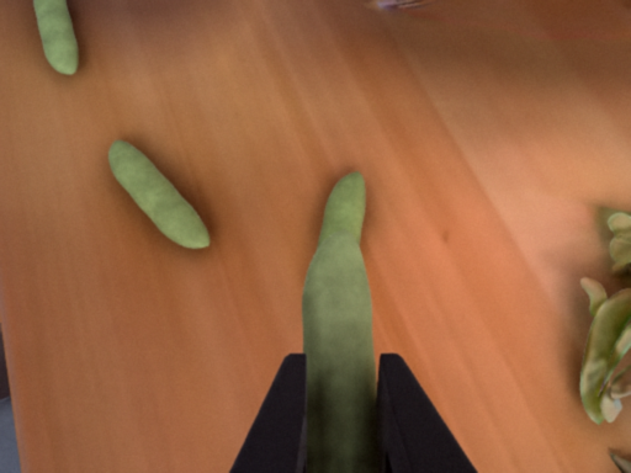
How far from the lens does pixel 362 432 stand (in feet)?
0.374

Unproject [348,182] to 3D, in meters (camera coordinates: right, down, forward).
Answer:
(0.010, -0.017, 0.222)

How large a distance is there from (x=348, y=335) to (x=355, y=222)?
97mm

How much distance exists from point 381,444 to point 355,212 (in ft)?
0.375

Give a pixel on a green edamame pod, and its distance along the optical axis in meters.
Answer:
[56,28], 0.266 meters

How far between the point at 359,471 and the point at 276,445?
3.1 cm

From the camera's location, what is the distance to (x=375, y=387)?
119 millimetres

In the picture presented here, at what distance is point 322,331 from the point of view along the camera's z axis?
12.1 cm

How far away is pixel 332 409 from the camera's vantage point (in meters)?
0.115

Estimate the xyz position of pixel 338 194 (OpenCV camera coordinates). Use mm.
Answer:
(7, -13, 220)

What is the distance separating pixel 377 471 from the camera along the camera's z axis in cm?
11.3

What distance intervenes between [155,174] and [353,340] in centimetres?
13.0

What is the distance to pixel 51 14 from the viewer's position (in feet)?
0.883

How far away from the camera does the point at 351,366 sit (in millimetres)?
118

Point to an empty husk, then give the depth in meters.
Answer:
(598, 393), 0.182 meters

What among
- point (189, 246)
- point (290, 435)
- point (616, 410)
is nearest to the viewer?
point (290, 435)

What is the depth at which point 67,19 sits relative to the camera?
27.0 cm

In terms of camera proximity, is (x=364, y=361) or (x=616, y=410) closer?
(x=364, y=361)

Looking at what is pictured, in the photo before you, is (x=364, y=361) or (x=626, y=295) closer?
(x=364, y=361)
